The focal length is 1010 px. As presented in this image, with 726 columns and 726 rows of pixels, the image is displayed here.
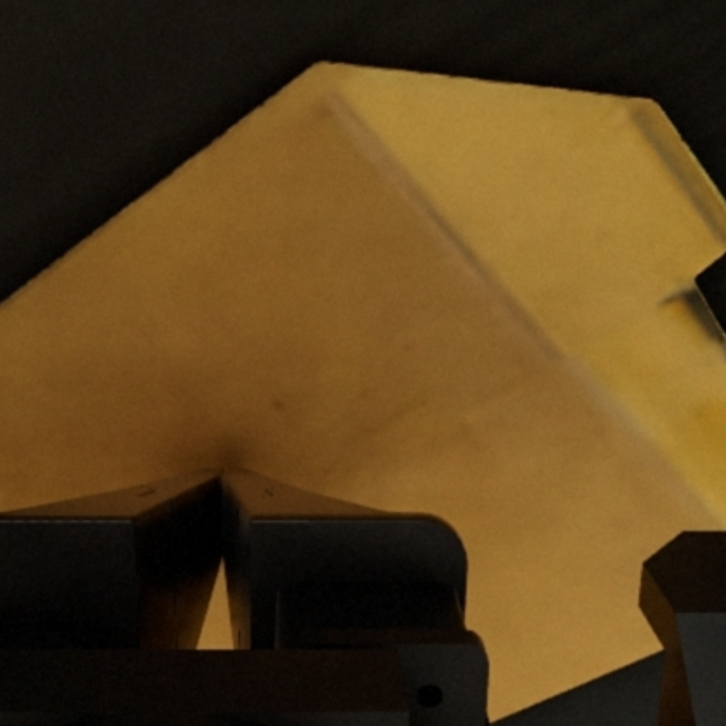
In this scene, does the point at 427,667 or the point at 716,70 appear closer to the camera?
the point at 427,667

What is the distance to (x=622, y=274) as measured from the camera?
18.2 cm

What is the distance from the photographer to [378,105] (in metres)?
0.157

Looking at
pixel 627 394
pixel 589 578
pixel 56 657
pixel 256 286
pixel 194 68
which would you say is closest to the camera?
pixel 56 657

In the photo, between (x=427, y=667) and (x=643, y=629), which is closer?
(x=427, y=667)

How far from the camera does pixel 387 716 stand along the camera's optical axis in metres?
0.101

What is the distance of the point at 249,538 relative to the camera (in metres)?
0.133

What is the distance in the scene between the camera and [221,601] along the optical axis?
0.774 feet

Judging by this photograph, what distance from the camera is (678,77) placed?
6.36 inches

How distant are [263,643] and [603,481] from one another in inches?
3.99

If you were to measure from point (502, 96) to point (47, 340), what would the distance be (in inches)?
3.63

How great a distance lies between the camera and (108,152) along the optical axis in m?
0.163

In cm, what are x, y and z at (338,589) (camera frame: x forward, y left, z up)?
(13.5, 0.3, -3.0)

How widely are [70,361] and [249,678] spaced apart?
0.098 meters

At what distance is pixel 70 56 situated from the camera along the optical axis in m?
0.151

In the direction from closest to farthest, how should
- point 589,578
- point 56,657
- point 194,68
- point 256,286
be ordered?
point 56,657 → point 194,68 → point 256,286 → point 589,578

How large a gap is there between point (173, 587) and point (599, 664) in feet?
0.465

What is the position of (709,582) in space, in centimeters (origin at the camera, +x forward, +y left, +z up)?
(12.1, -4.0, -2.5)

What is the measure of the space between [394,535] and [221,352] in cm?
6.6

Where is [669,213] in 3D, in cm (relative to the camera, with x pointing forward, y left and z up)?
(17.4, -5.2, 2.6)

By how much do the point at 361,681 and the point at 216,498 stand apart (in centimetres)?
8.7

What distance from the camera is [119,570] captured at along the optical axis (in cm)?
13.3

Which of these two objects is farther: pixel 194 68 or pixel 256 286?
pixel 256 286
